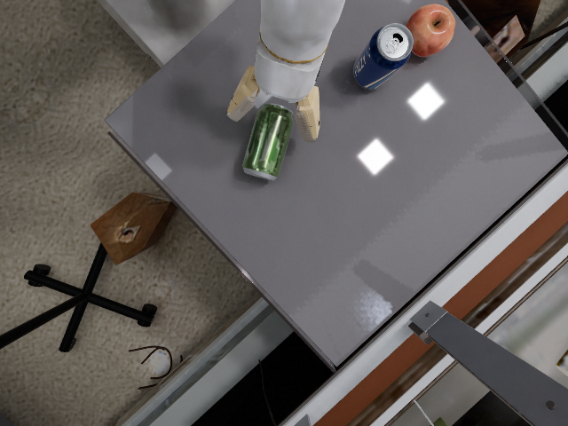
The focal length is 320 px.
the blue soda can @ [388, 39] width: 6.1cm
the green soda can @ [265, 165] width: 6.5cm
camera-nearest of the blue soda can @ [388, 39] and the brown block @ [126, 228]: the blue soda can
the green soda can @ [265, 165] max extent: 12.5cm
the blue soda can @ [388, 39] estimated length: 11.9cm
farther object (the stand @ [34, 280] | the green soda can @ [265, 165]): the stand
